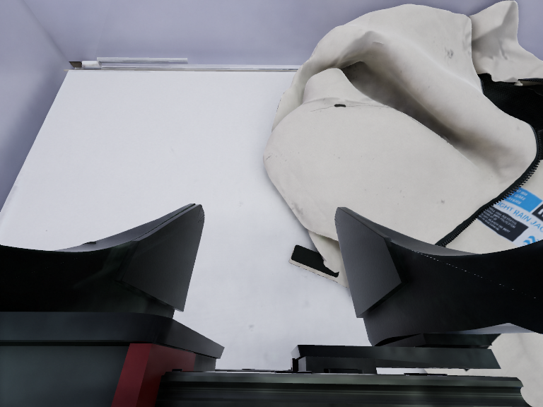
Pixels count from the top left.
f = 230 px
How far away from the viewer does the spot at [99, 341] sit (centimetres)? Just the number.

2.9

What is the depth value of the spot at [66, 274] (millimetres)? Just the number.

59

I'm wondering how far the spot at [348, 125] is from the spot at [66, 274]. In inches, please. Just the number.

12.2

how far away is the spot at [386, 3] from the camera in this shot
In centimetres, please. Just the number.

39.4

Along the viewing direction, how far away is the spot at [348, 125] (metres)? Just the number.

0.299

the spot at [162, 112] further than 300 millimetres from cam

yep

